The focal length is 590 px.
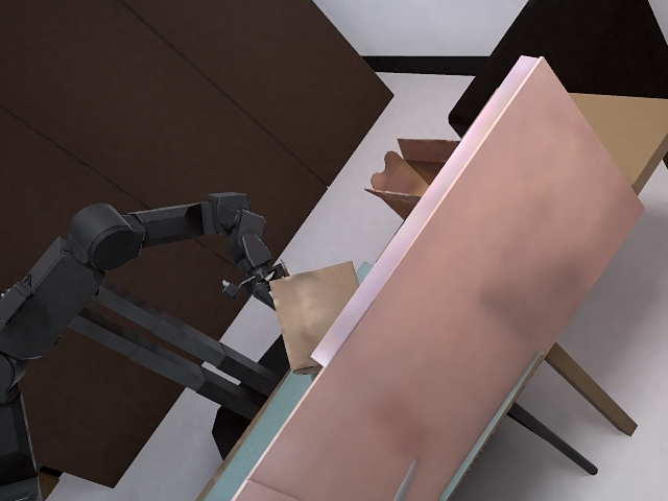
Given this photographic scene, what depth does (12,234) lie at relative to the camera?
230.8 centimetres

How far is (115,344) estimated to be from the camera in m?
1.571

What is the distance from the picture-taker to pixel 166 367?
166.2 centimetres

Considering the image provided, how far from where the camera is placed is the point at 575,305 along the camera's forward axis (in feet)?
3.743

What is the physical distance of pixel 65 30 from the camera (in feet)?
7.271

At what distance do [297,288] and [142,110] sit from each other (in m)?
1.483

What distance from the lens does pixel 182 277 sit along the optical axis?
8.936 ft

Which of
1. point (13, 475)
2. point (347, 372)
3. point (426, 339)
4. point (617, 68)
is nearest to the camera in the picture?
point (347, 372)

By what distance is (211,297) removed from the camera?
9.284 ft

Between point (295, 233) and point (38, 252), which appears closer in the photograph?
point (38, 252)

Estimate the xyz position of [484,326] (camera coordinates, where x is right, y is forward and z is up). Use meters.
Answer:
(0.259, 1.017, -0.130)

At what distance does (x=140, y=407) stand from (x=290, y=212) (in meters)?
1.171

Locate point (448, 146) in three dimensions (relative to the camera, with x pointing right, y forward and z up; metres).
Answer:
(0.243, 1.261, 0.221)

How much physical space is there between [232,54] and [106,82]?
1.781 feet

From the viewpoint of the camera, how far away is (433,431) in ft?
3.383

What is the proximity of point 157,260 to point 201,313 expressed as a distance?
355 mm

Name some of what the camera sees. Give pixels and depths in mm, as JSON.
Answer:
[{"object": "backdrop panel", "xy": [428, 313], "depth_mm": 935}]

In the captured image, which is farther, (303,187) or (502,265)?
(303,187)
